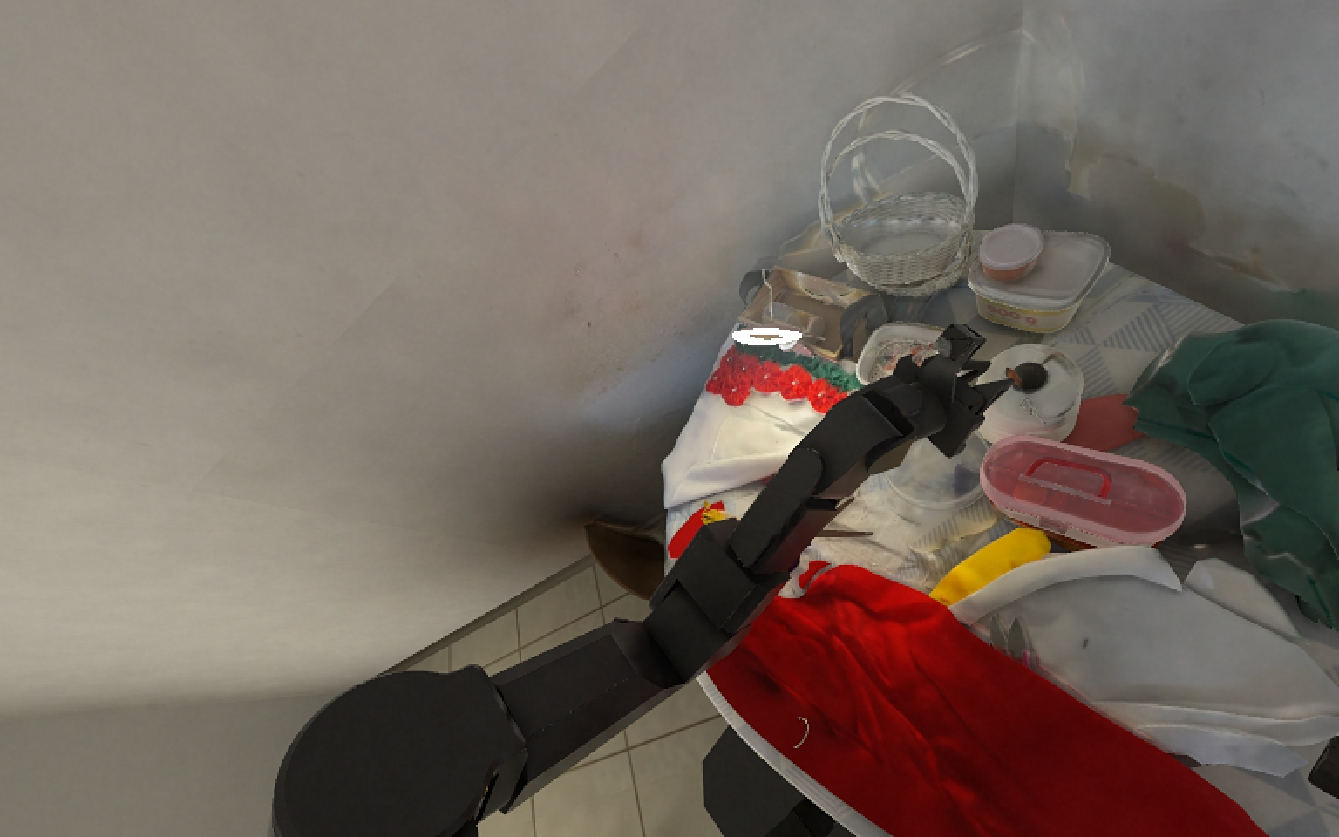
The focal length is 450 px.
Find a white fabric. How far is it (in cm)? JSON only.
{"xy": [1249, 701], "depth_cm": 36.8}
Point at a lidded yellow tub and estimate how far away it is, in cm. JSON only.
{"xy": [1003, 318], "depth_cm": 64.1}
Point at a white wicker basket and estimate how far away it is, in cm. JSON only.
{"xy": [937, 229], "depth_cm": 70.7}
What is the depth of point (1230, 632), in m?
0.392
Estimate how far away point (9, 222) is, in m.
0.527
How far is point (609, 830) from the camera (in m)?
1.425
